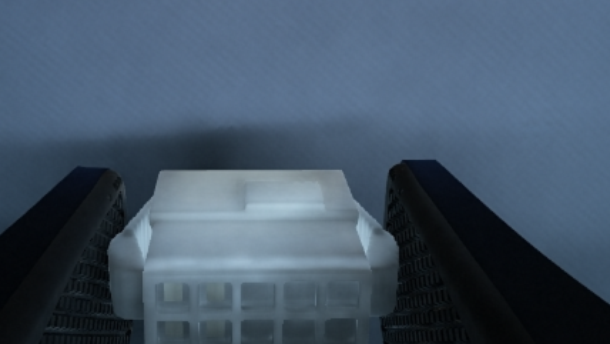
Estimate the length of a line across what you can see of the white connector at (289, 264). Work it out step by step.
True span ≈ 3.0 cm
Edges: (108, 264), (399, 264)
Span in the image = 399 - 108 = 291 px
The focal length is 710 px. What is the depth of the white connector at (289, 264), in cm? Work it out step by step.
Depth = focal length × true span / span in the image = 710 × 3.0 / 291 = 7.3 cm
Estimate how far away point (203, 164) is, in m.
0.124
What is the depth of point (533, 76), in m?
0.119
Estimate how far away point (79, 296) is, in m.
0.070
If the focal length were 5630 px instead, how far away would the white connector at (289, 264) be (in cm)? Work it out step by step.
Depth = focal length × true span / span in the image = 5630 × 3.0 / 291 = 58.0 cm
